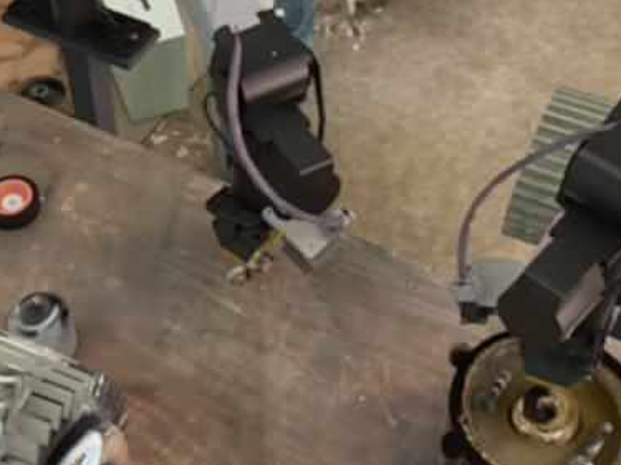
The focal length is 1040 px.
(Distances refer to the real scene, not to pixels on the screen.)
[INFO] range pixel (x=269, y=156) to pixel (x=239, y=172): 6.9 centimetres.
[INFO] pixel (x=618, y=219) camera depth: 77.8 centimetres.
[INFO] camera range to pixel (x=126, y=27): 138.5 centimetres.
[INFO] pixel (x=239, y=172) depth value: 103.5 centimetres.
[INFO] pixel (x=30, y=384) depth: 72.7 centimetres.
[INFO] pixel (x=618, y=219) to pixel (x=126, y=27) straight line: 80.9 centimetres.
